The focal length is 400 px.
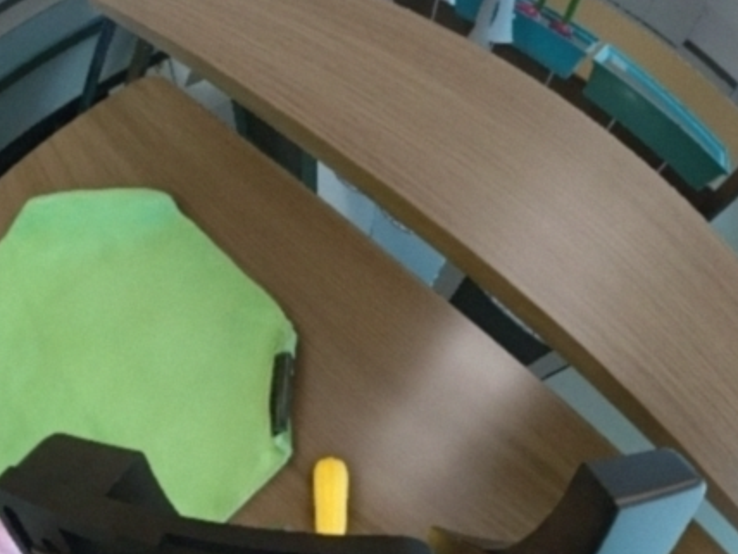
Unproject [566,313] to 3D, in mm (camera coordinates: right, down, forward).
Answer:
(66, 12, 122)

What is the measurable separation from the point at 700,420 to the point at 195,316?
26.9cm

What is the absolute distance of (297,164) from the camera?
89.2 cm

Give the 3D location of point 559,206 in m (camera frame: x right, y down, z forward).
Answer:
(0.075, -0.028, 0.144)

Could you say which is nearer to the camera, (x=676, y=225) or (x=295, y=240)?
(x=676, y=225)

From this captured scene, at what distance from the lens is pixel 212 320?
235 millimetres

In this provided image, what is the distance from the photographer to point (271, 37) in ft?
0.592

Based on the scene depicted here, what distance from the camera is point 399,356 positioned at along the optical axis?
0.788 ft

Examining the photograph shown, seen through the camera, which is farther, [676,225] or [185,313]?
[185,313]

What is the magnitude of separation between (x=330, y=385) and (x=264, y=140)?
2.770 feet

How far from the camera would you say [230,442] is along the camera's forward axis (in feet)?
0.665

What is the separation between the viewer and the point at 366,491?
0.201 m

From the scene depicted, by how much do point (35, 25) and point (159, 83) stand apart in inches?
25.28

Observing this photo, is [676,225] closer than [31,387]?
Yes

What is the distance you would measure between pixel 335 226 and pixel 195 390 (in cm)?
14.4

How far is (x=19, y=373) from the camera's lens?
0.198 metres

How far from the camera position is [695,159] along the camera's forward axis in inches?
16.83

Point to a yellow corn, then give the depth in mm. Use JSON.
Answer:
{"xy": [333, 472], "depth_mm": 188}
